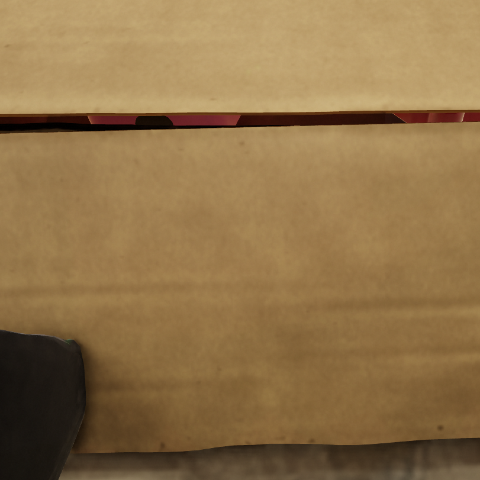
- Do we move right or left to line up with the surface at (x=166, y=47)?
a. left
b. right
- a. left
- how much further forward from fingertips to the surface at (x=413, y=16)
a. 0.017m
b. 0.005m
c. 0.031m
d. 0.010m
- c. 0.031m
- How far in front of the tool tip does the surface at (x=166, y=47) sit along the approach axis, ignoring sideways offset?
a. 0.036m
b. 0.025m
- b. 0.025m
